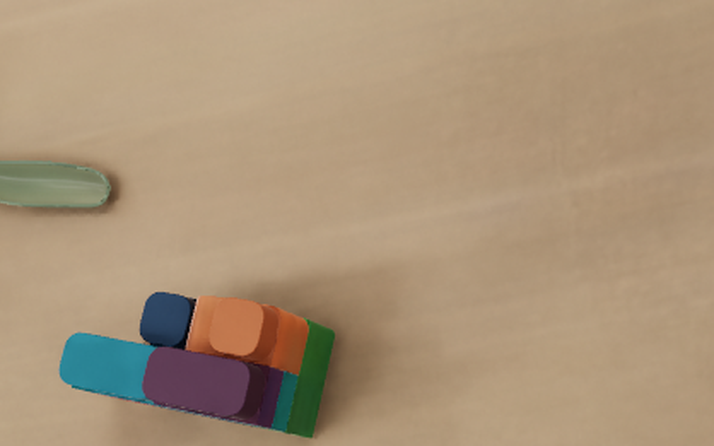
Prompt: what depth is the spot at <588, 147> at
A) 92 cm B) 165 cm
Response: A

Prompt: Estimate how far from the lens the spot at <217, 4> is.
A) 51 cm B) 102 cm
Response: B

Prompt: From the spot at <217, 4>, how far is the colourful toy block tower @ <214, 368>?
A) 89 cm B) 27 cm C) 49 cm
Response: B

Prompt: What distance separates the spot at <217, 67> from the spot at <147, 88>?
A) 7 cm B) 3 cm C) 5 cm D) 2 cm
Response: C

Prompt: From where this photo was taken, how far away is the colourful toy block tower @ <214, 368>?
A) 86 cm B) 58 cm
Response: A

